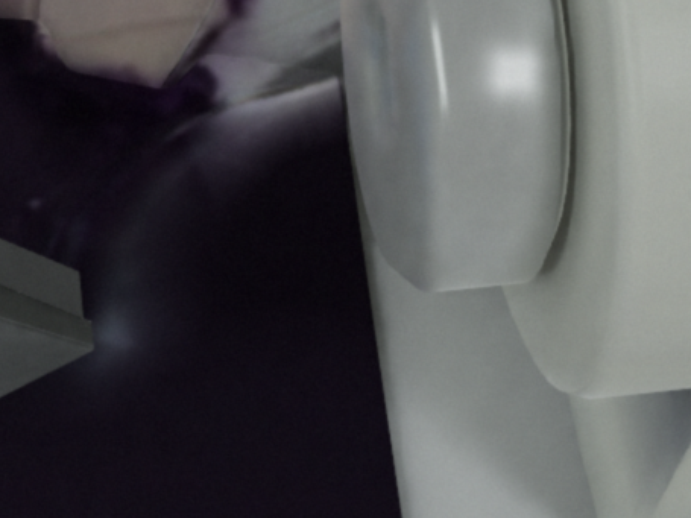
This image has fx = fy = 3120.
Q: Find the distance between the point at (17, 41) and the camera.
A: The distance from the camera to the point at (17, 41) is 570 mm.
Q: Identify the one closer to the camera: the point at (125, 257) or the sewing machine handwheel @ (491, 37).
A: In the comparison between the point at (125, 257) and the sewing machine handwheel @ (491, 37), the closer to the camera is the sewing machine handwheel @ (491, 37).
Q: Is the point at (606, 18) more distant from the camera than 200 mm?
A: Yes
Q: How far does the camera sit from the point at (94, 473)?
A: The camera's distance to the point at (94, 473) comes out to 536 mm.
